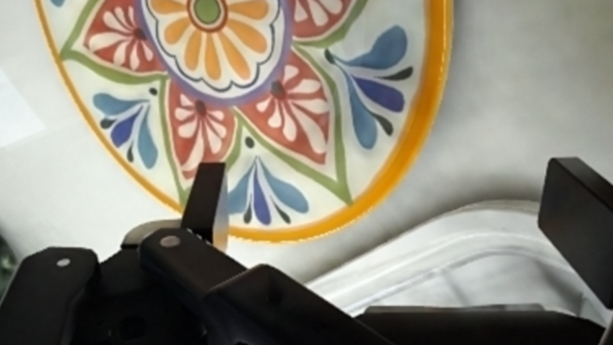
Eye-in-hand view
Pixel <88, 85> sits 36 centimetres from the camera.
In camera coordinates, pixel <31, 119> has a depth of 44 centimetres.
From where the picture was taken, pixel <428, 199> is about 28 centimetres away.
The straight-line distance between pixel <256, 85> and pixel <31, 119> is 24 centimetres.
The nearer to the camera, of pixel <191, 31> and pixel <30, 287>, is pixel <30, 287>.
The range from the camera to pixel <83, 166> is 43 centimetres.
